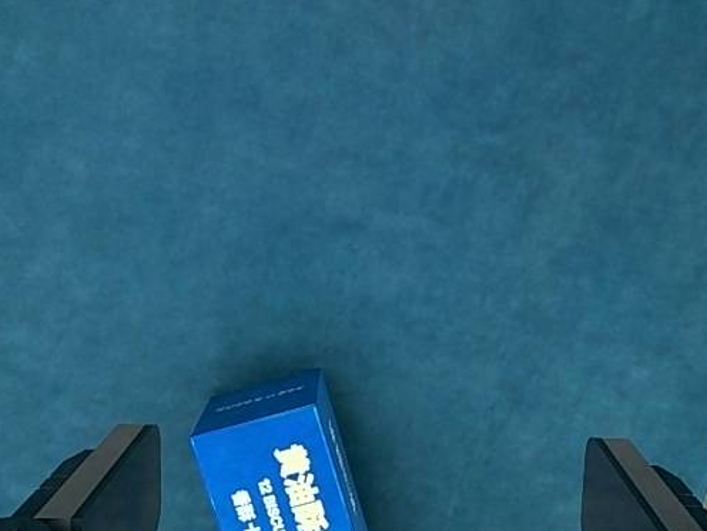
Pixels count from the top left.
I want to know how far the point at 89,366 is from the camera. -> 35.5 cm
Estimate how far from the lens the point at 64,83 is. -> 33.1 cm
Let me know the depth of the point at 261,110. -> 33.0 cm
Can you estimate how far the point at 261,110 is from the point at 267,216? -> 4.7 cm
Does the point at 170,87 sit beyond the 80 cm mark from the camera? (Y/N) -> N
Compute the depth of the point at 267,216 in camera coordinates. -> 33.9 cm
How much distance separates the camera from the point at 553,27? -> 32.0 cm
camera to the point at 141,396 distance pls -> 35.7 cm
